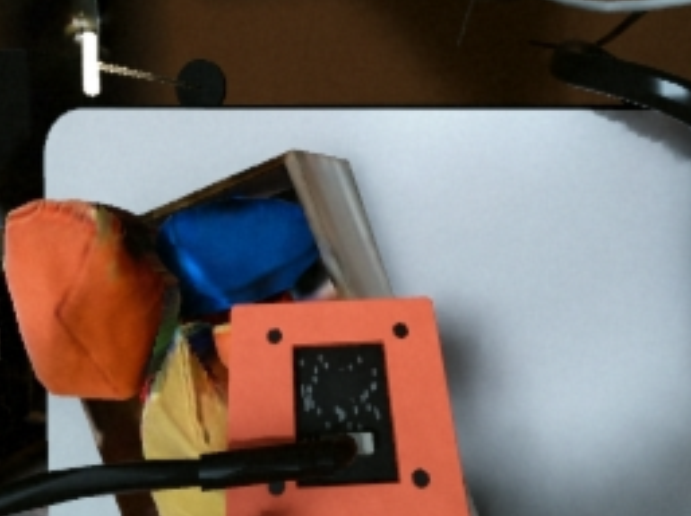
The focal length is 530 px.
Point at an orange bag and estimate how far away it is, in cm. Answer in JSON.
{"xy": [68, 272], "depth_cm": 18.9}
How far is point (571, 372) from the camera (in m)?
0.244
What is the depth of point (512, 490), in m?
0.257
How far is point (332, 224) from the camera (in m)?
0.225
